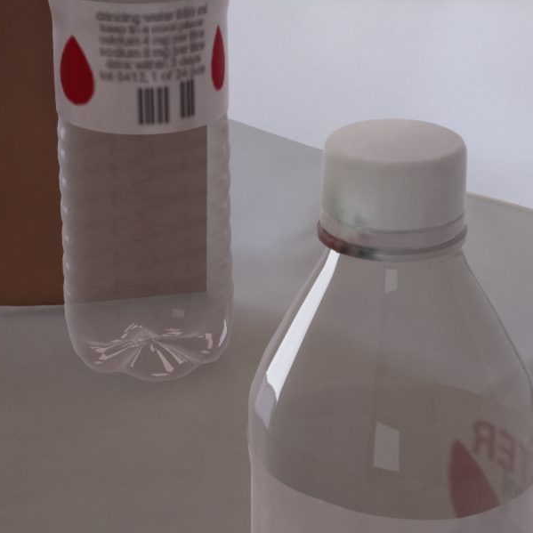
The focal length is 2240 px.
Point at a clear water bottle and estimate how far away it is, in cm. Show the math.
Location: (161, 153)
Edge pixels: (58, 117), (227, 115)
Apparent span = √((227 − 58)² + (117 − 115)²) = 169 px
True span ≈ 6.5 cm
Depth = focal length × true span ÷ apparent span = 2240 × 6.5 ÷ 169 = 86.2 cm
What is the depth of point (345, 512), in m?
0.474
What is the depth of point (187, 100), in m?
0.840
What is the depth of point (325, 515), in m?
0.479
